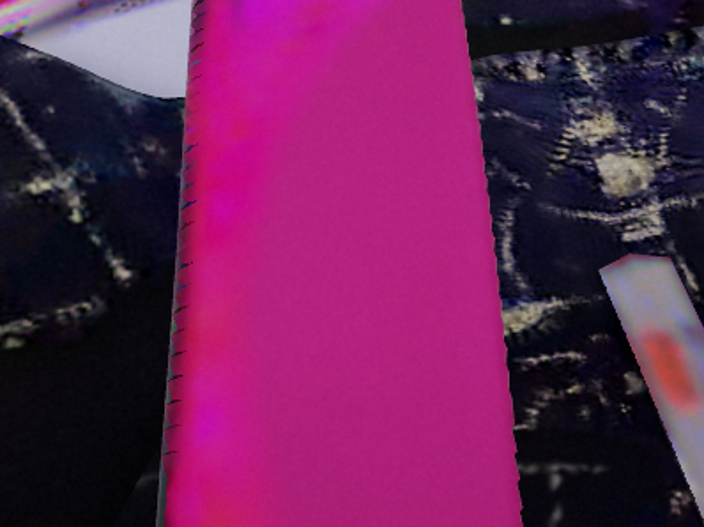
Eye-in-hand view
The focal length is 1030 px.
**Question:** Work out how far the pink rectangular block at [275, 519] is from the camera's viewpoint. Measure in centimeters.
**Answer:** 10.2 cm

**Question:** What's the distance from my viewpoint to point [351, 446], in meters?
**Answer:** 0.107 m

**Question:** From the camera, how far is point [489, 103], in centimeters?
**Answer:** 22.9 cm

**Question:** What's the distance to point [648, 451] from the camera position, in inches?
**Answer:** 7.0 in

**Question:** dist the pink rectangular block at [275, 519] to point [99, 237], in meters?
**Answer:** 0.130 m

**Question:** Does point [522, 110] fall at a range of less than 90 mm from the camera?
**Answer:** No

